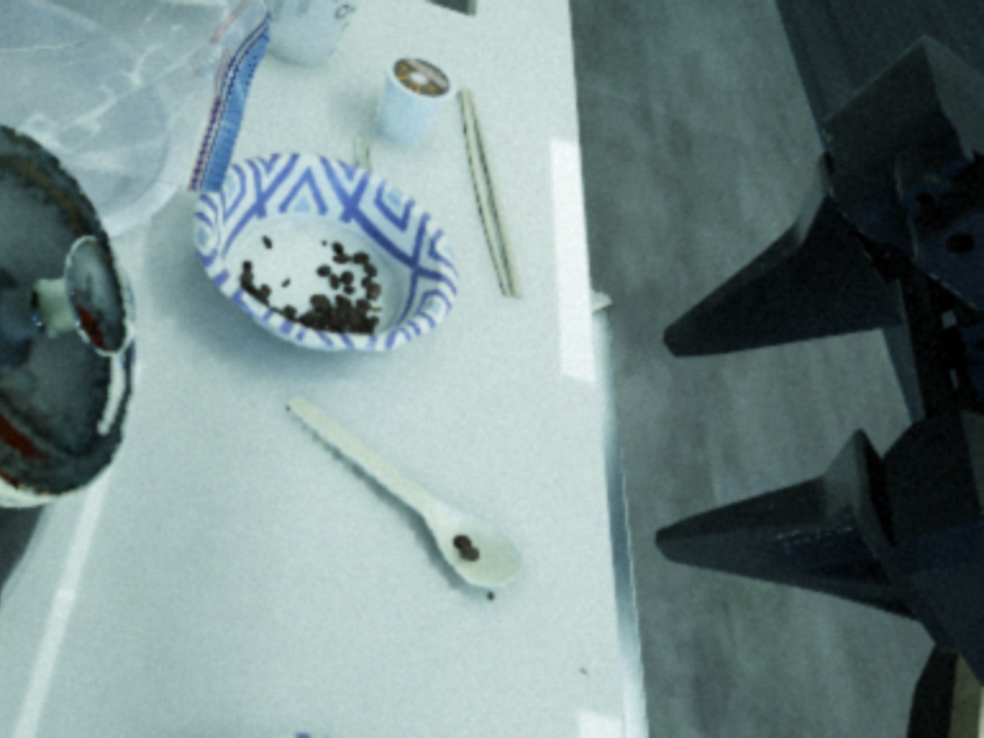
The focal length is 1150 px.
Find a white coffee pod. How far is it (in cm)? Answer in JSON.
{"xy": [424, 78], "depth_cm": 76.0}
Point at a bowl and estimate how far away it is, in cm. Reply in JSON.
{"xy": [231, 229], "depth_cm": 65.5}
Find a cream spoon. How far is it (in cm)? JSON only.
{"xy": [503, 567], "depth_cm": 56.9}
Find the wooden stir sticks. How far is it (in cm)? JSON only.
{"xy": [506, 244], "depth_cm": 74.1}
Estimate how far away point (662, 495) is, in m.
1.869
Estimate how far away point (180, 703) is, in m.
0.481
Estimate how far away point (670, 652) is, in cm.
167.0
